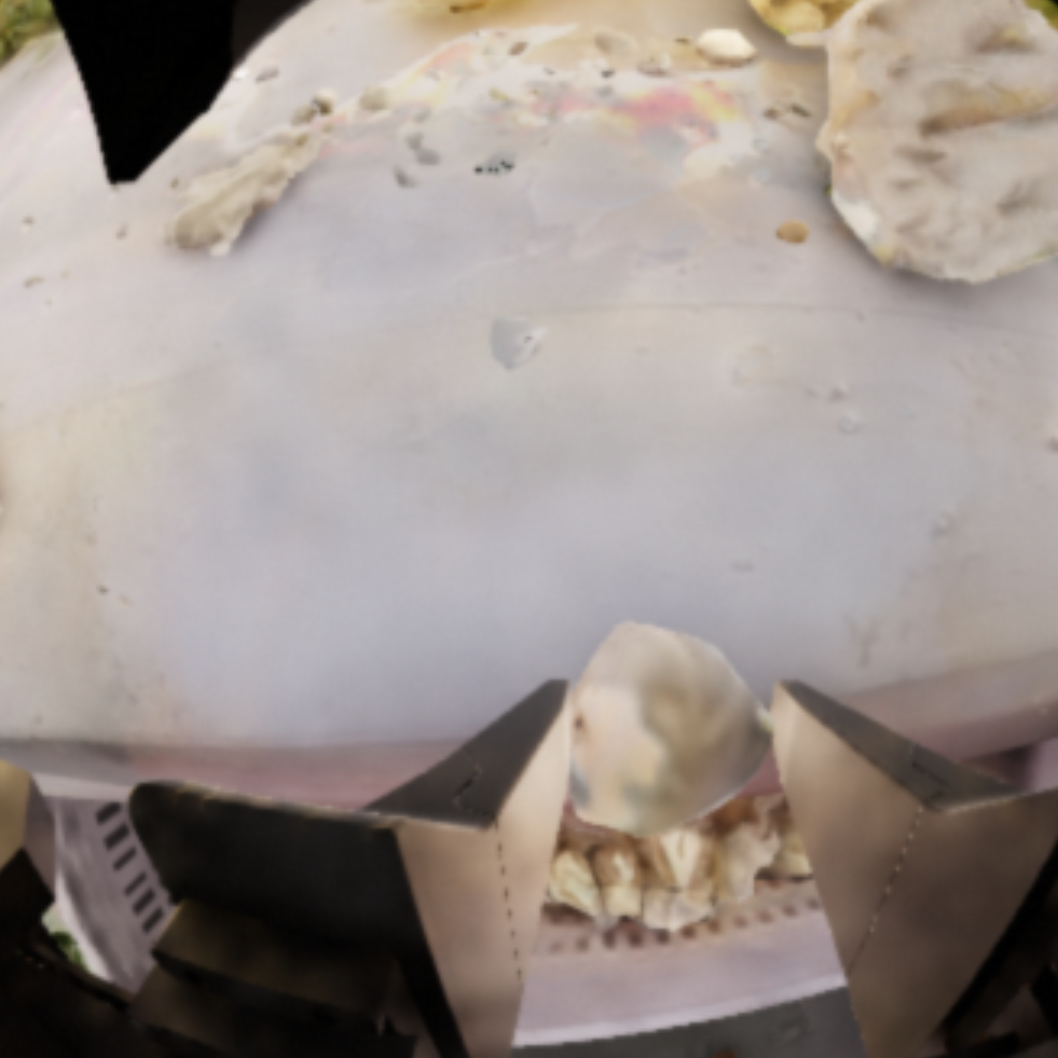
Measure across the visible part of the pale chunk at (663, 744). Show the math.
Actual size ≈ 4.1 cm
Edges: (635, 837), (696, 637)
Size in the image = √((696 - 635)² + (837 - 637)²) = 209 px
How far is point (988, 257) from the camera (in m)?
0.15
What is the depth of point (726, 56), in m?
0.15
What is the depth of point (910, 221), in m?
0.15
